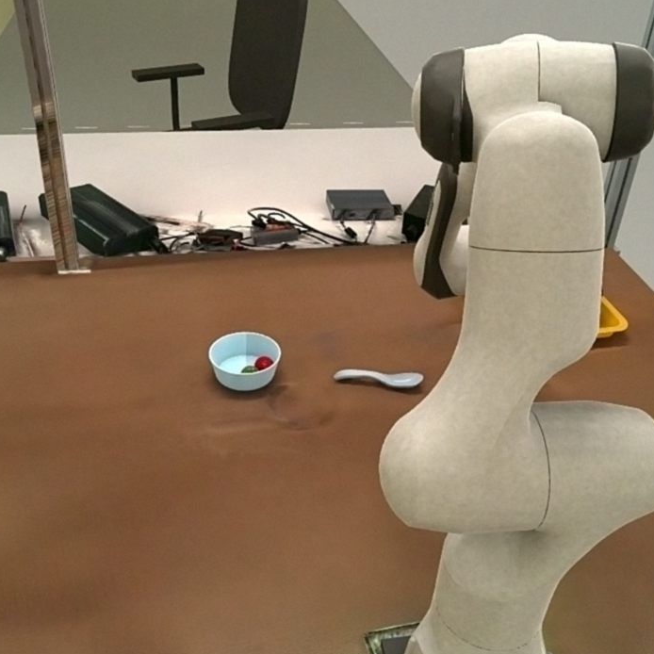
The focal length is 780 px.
- Could you figure out which of the blue bowl at (234, 349) and pixel (224, 171) is farther away?
- Pixel (224, 171)
- So how far away from us is pixel (447, 471) in this picture in metres?
- About 0.63 metres
- i need the depth for pixel (311, 606)
Use metres.
- About 0.97 metres
